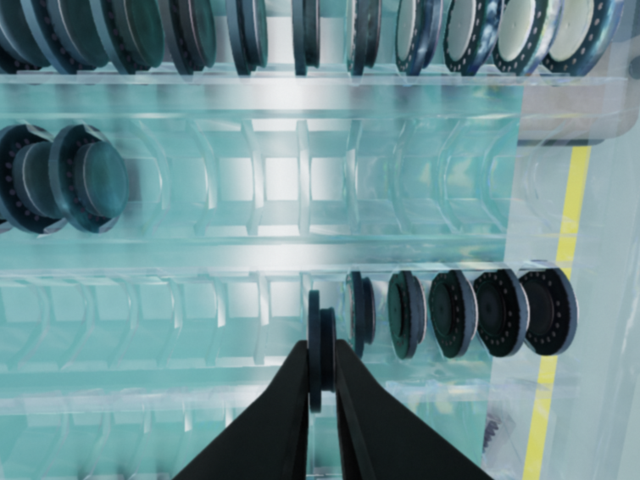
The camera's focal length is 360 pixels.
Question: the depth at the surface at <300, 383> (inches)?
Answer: Roughly 3.1 in

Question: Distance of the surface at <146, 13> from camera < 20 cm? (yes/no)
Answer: Yes

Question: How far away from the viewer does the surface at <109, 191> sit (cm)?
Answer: Roughly 13.8 cm

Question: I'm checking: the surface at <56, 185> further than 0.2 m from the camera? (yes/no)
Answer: No

